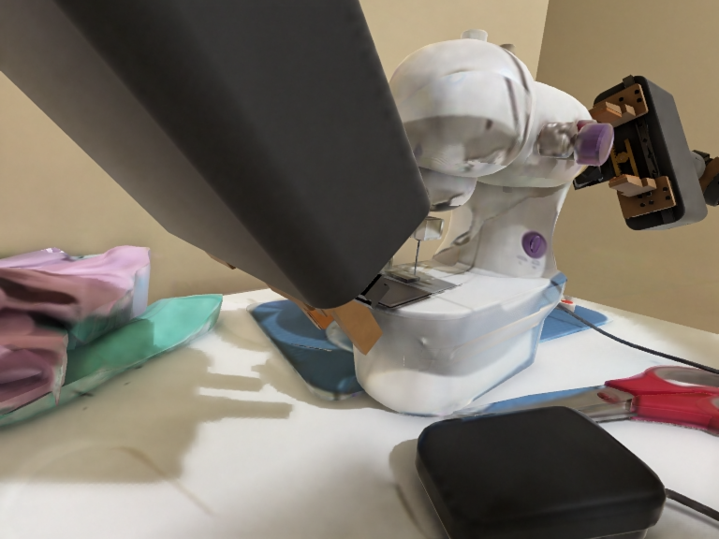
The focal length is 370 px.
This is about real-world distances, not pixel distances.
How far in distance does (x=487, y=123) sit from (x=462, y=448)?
5.74 inches

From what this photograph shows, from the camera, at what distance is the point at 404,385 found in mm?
209

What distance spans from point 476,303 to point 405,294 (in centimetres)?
3.7

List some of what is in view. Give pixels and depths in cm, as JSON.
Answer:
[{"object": "dark grey cord", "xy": [662, 354], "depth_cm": 30.8}, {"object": "black cable", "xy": [706, 509], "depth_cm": 15.6}, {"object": "mint green cloth", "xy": [100, 365], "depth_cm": 23.1}]

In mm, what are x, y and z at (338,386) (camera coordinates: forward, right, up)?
(242, -14, -76)

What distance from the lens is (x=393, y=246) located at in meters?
0.090

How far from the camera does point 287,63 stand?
61 millimetres

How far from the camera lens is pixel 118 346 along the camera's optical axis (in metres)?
0.245

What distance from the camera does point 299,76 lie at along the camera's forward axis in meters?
0.063

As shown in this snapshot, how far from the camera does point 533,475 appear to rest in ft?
0.505

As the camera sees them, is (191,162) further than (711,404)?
No

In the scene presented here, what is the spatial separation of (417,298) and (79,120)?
0.498 feet

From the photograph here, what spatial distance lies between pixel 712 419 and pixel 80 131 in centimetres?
34.6

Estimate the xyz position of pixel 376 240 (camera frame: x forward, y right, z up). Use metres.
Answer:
(0.086, 0.004, 0.007)

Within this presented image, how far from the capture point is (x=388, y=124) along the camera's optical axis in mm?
80

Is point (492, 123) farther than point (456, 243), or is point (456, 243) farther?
point (456, 243)

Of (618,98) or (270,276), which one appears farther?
(618,98)

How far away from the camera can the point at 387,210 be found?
0.281ft
